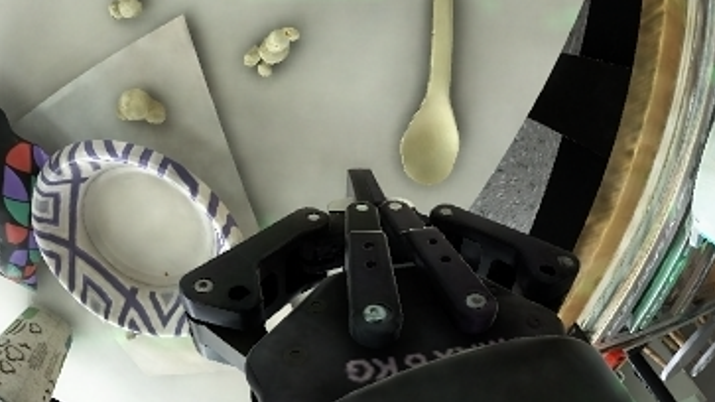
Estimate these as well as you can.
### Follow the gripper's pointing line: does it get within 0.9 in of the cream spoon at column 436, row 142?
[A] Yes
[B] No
B

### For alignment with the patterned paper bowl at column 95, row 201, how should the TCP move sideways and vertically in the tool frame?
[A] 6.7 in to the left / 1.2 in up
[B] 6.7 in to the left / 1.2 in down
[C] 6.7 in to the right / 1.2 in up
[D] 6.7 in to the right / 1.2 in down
B

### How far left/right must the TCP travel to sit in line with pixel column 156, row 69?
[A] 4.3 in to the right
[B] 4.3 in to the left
B

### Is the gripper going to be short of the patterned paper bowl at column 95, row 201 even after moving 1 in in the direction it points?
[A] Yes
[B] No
A

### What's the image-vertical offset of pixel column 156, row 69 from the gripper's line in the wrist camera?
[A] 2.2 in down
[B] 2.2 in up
B

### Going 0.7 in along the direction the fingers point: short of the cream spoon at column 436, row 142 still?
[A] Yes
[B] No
A

